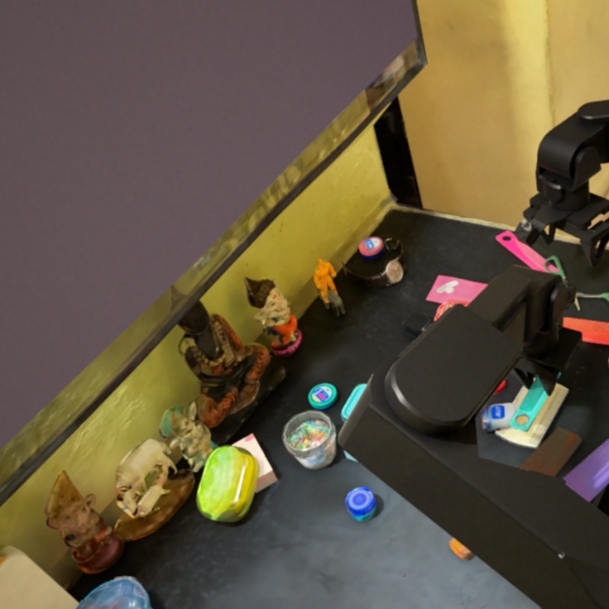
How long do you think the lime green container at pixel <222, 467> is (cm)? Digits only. 10.4
